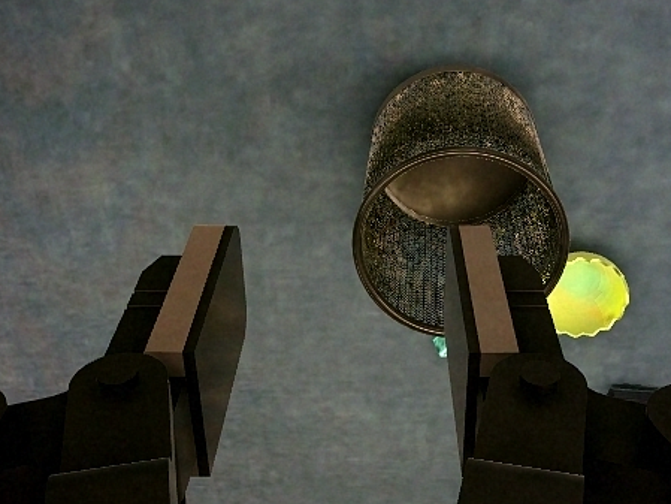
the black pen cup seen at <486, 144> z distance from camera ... 14.5 inches
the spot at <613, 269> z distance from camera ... 18.9 inches
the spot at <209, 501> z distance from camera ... 23.6 inches
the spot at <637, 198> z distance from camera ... 18.6 inches
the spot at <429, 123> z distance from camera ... 15.3 inches
